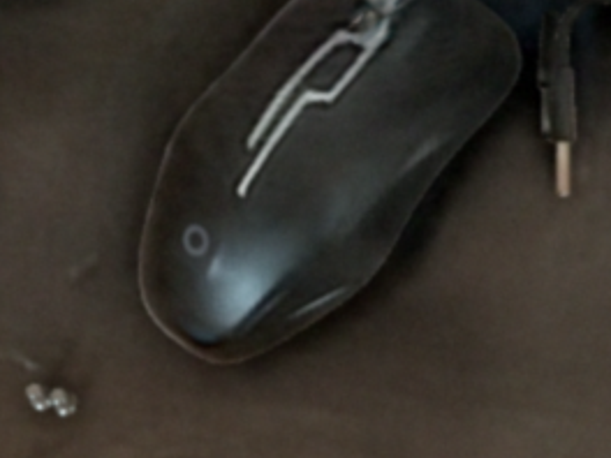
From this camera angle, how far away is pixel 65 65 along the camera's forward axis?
0.77 meters

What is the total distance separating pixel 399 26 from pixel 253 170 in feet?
0.19

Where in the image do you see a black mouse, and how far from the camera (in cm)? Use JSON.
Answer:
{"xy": [302, 220], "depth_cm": 70.2}

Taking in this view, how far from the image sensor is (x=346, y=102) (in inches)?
27.83

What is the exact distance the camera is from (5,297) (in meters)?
0.75

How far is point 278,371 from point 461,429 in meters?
0.05

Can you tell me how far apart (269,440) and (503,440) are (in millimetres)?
62

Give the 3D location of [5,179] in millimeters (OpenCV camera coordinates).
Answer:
(-84, -14, 759)

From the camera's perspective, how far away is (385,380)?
72.2cm

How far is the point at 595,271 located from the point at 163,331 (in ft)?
0.39

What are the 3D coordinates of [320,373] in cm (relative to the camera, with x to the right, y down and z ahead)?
(0.4, 3.9, 72.5)

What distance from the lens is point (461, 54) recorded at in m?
0.72

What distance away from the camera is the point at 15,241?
75.2 cm

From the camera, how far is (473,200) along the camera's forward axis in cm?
73.3

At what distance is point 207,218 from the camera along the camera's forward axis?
0.71 metres
